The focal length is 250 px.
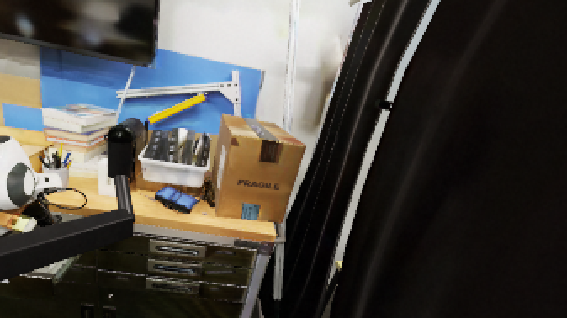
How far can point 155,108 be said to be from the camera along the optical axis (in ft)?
4.532

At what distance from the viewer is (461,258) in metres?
0.552

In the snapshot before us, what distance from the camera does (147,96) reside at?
1.352 meters

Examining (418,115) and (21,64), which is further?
(21,64)

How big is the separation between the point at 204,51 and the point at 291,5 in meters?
0.492

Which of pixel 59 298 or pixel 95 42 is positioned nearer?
pixel 59 298

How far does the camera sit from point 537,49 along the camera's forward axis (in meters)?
0.532

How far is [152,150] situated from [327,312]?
1.704 meters

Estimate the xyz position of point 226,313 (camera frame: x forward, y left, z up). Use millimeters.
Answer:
(950, 255, -648)

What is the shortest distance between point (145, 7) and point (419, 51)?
1087mm

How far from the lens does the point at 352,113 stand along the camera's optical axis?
3.820ft

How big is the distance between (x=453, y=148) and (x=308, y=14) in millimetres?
1171

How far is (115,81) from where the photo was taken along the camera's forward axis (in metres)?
1.284

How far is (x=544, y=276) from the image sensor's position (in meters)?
0.437

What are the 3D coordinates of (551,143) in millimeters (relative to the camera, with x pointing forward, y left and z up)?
(471, -365, 13)

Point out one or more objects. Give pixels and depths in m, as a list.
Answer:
- cabinet drawer (216, 271): 0.867 m
- cardboard box (258, 194): 0.887 m

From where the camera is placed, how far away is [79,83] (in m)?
1.236

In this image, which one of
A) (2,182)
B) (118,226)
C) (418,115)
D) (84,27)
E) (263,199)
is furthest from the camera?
(84,27)
